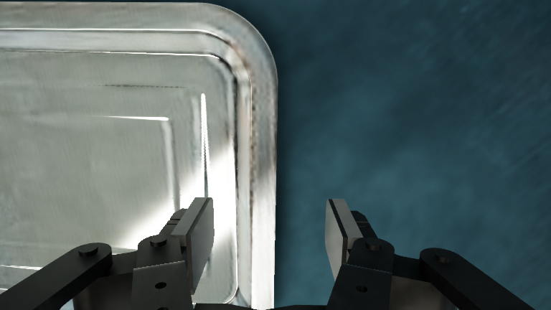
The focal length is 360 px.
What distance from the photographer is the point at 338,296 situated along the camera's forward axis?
7.8cm

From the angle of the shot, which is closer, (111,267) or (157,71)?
(111,267)

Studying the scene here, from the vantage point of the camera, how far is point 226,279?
207 millimetres

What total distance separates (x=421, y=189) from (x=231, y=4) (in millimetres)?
130

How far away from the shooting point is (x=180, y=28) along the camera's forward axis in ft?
0.52

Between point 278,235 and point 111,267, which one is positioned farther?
point 278,235

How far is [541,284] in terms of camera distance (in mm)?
192

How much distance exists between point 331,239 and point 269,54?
82 mm

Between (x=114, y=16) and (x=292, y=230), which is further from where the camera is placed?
(x=292, y=230)

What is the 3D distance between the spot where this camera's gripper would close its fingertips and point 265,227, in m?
0.03

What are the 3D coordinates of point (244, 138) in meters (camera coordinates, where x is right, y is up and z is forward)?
(-0.015, 0.008, 0.176)

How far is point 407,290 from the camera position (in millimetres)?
103

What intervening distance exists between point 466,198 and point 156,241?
152mm

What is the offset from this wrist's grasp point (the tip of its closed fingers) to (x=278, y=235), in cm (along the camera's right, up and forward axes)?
(0.4, -1.6, 4.9)

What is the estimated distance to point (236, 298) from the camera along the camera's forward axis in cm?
20.8

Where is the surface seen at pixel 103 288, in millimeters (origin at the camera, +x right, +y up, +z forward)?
(-48, -37, 102)

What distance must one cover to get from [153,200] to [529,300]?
20.9 cm

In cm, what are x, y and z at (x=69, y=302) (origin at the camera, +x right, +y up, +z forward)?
(-12.3, -8.8, 21.8)

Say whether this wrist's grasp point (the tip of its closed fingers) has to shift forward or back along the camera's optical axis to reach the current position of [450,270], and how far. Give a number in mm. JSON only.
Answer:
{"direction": "back", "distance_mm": 54}

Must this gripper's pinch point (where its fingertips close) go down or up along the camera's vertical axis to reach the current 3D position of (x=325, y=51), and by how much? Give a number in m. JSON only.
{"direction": "up", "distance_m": 0.078}

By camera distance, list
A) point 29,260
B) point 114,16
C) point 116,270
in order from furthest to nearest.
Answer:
point 29,260 > point 114,16 > point 116,270

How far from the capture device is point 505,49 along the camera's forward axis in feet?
0.54

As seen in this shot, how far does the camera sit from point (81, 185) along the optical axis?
0.660 feet

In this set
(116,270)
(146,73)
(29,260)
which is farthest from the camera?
(29,260)

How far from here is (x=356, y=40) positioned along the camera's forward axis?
17.0 centimetres

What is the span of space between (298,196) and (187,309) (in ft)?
0.41

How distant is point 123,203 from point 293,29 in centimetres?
13.0
